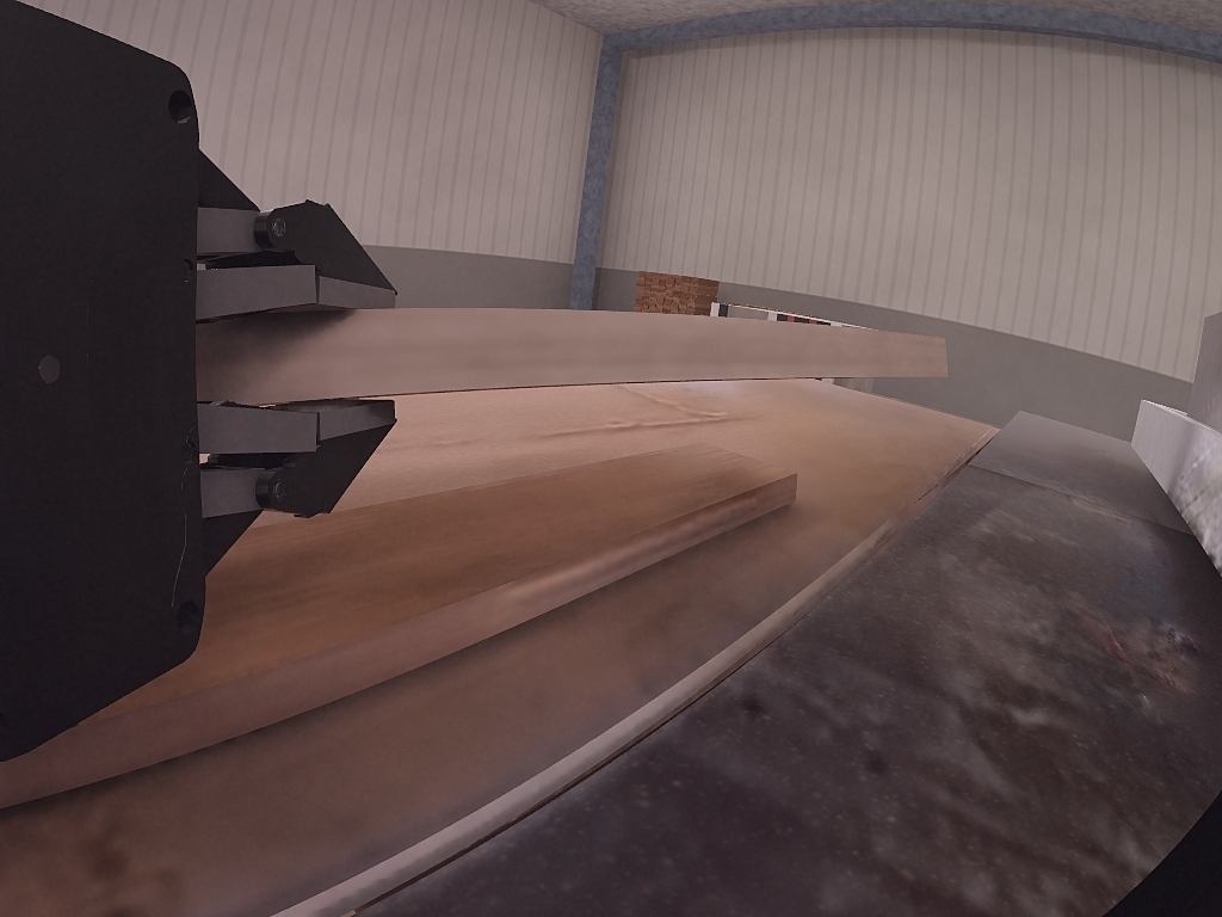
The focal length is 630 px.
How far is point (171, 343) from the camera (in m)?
0.07
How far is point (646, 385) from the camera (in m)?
0.87
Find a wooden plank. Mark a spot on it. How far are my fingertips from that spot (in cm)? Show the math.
Where the fingertips would meet: pixel (349, 358), depth ≈ 15.9 cm
Wooden plank: pixel (380, 358), depth ≈ 14.2 cm
Forward = object depth - fingertip depth = 14.2 - 15.9 = -1.7 cm
Right of the fingertips ≈ 1.6 cm
Down from the fingertips ≈ 0.3 cm
Total distance = sqrt(forward^2 + right^2 + down^2) = sqrt((-1.7)^2 + 1.6^2 + 0.3^2) = 2.4 cm
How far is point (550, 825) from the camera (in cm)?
14.6
